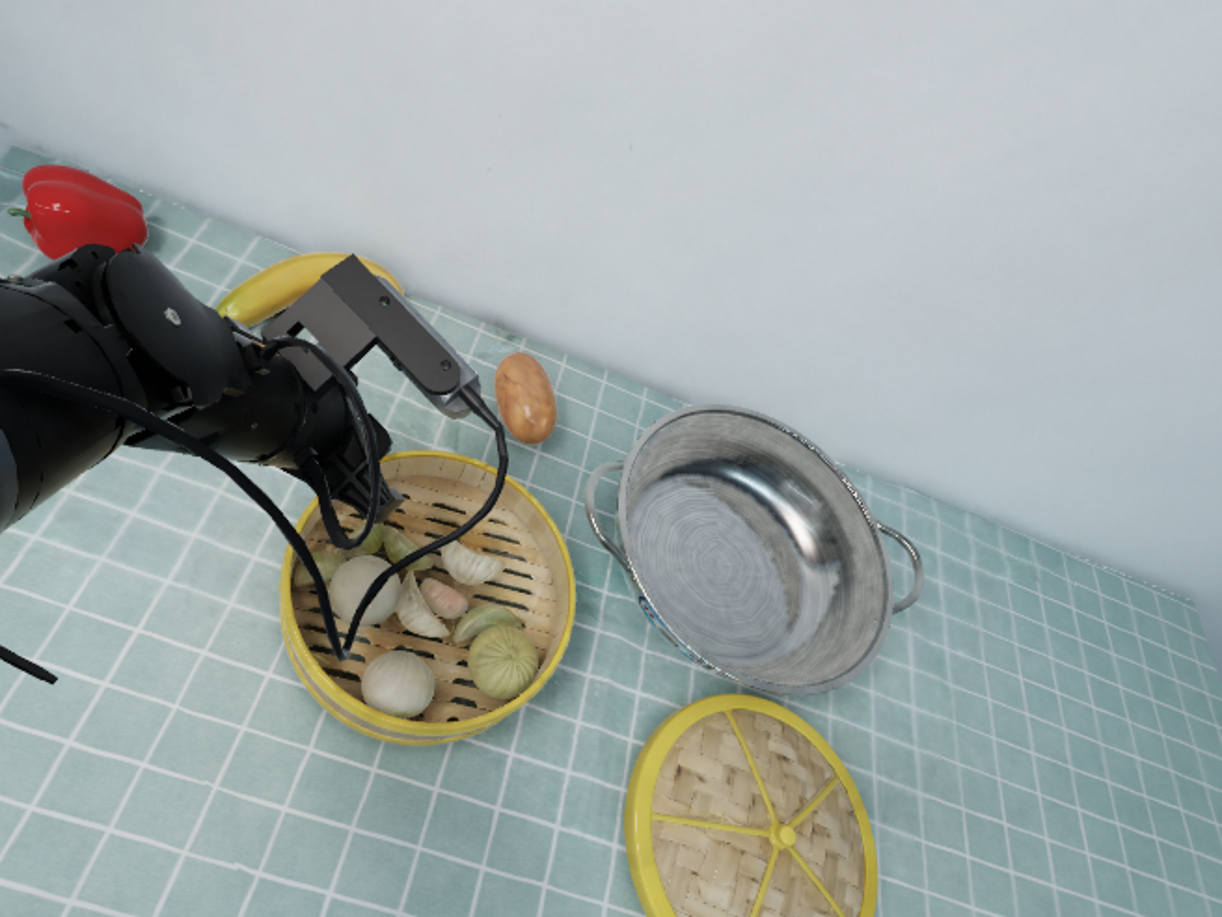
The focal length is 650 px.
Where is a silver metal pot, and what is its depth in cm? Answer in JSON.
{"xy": [770, 573], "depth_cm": 65.3}
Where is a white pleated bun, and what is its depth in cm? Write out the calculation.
Location: (390, 677)
Opposite edges: (365, 671), (433, 694)
Apparent size = √((433 − 365)² + (694 − 671)²) = 72 px
Actual size ≈ 4.9 cm
Depth = focal length × actual size ÷ apparent size = 650 × 4.9 ÷ 72 = 44.2 cm
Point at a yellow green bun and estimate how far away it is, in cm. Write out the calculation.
Location: (505, 668)
Opposite edges: (502, 626), (502, 698)
Apparent size = 698 − 626 = 72 px
Actual size ≈ 5.2 cm
Depth = focal length × actual size ÷ apparent size = 650 × 5.2 ÷ 72 = 46.9 cm
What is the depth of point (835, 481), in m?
0.65
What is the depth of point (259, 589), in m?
0.50
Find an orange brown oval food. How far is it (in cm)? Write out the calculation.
Location: (513, 375)
Opposite edges: (510, 354), (540, 443)
Apparent size = √((540 − 510)² + (443 − 354)²) = 94 px
Actual size ≈ 9.0 cm
Depth = focal length × actual size ÷ apparent size = 650 × 9.0 ÷ 94 = 62.2 cm
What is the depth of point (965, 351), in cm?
60.1
